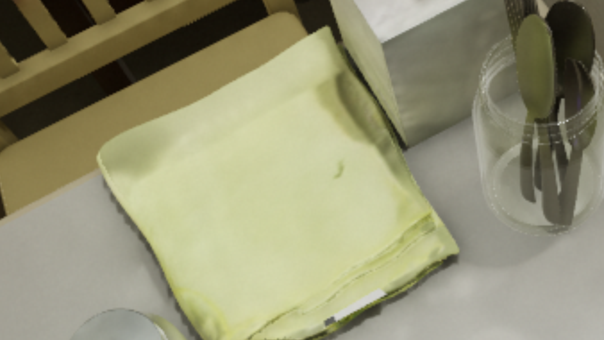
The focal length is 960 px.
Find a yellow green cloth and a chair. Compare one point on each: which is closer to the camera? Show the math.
Yellow green cloth: pixel (288, 156), depth ~ 68.2 cm
Chair: pixel (52, 160), depth ~ 112.8 cm
Depths: 68.2 < 112.8
Closer: yellow green cloth
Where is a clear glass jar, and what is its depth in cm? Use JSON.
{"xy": [563, 192], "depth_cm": 58.4}
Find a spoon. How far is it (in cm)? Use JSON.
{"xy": [536, 67], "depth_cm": 54.9}
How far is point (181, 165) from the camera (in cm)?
69.0
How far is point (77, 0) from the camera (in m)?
1.405
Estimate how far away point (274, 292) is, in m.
0.633
